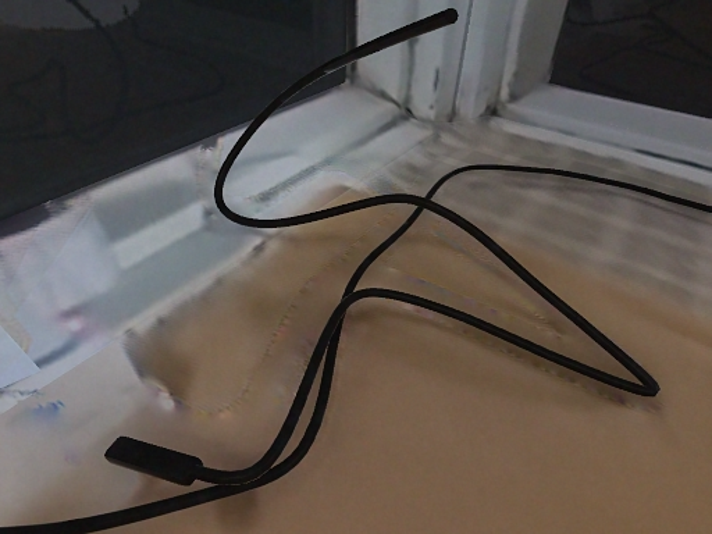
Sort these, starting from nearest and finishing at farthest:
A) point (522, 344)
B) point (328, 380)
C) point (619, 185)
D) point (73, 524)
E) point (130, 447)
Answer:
point (73, 524), point (130, 447), point (328, 380), point (522, 344), point (619, 185)

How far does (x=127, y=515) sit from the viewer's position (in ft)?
0.409

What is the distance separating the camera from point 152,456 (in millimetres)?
139

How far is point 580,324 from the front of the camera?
18.8 cm

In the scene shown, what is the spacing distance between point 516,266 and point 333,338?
0.082 meters

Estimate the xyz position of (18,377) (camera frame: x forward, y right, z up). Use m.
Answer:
(0.154, -0.111, -0.037)

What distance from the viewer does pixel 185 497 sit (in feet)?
0.431

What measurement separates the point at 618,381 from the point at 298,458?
0.125 m

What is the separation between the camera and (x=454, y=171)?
0.308 m

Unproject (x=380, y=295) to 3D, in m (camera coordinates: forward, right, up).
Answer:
(0.207, 0.011, -0.013)

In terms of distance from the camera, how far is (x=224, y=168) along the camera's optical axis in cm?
23.7

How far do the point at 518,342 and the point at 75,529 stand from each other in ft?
0.528

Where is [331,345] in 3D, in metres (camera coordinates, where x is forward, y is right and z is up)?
(0.185, -0.010, -0.031)

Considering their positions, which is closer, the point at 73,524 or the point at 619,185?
the point at 73,524

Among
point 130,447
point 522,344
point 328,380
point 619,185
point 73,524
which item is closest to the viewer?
point 73,524

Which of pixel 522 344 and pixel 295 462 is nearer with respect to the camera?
pixel 295 462

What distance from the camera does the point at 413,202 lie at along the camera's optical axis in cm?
20.0

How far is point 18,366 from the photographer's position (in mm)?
154

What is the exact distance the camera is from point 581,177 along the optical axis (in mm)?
309

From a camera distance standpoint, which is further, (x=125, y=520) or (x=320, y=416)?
(x=320, y=416)

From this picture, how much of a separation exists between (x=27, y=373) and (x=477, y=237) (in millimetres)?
172

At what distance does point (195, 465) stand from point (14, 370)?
7.1cm

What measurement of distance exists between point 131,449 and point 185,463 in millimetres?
18
